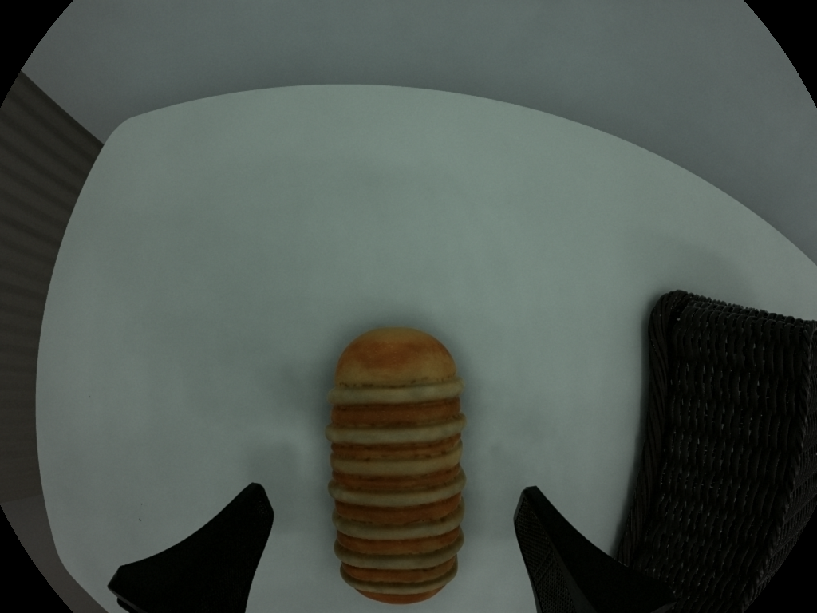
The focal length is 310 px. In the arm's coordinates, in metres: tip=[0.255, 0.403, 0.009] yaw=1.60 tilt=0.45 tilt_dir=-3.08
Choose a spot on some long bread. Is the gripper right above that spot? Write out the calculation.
Long bread: at (416, 511)
Going straight down, the gripper lands at: (393, 501)
Error right in the picture ≈ 0.010 m
Error up in the picture ≈ -0.006 m
Picture right, in the arm's axes = (cos(yaw), sin(yaw)) = (cos(1.60), sin(1.60)) = (-0.029, 1.000)
Picture up, in the arm's axes = (-sin(yaw), cos(yaw)) = (-1.000, -0.029)
Move = error right * picture right + error up * picture up = 0.010 * (-0.029, 1.000) + (-0.006) * (-1.000, -0.029) = (0.006, 0.010) m
New position = tip + move = (0.255, 0.403) + (0.006, 0.010) = (0.261, 0.413) m
Distance to move = sqrt(0.006^2 + 0.010^2) = 0.012 m
Lined up (within 0.02 m)? 0.012 < 0.02, so yes
